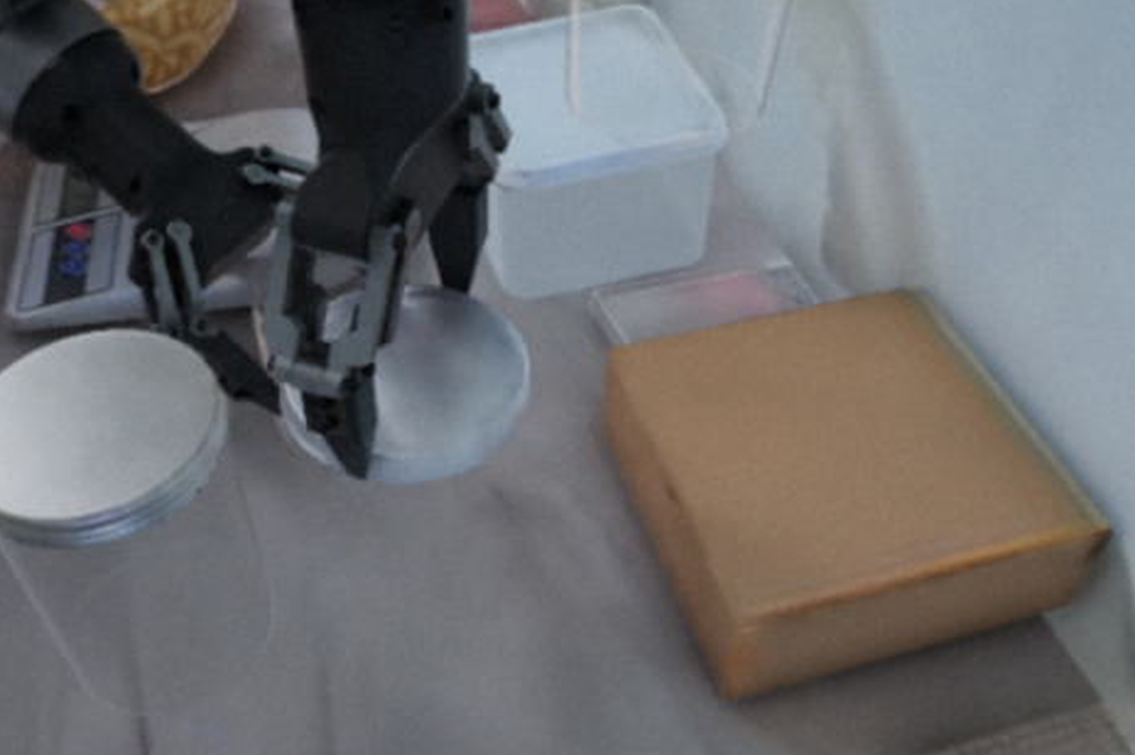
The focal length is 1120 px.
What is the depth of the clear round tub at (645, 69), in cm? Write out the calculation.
True size ≈ 10.1 cm
Edge pixels: (566, 39), (781, 39)
Size in the image = 781 - 566 = 215 px
Depth = focal length · true size / size in the image = 1120 · 10.1 / 215 = 52.6 cm
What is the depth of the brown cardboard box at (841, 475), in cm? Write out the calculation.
True size ≈ 17.1 cm
Edge pixels: (647, 531), (1029, 423)
Size in the image = √((1029 - 647)² + (531 - 423)²) = 397 px
Depth = focal length · true size / size in the image = 1120 · 17.1 / 397 = 48.2 cm
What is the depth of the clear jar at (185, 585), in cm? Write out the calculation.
True size ≈ 8.5 cm
Edge pixels: (51, 632), (262, 559)
Size in the image = √((262 - 51)² + (632 - 559)²) = 223 px
Depth = focal length · true size / size in the image = 1120 · 8.5 / 223 = 42.7 cm
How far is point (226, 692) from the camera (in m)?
0.475
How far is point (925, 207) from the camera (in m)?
0.534
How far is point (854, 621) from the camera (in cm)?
44.4
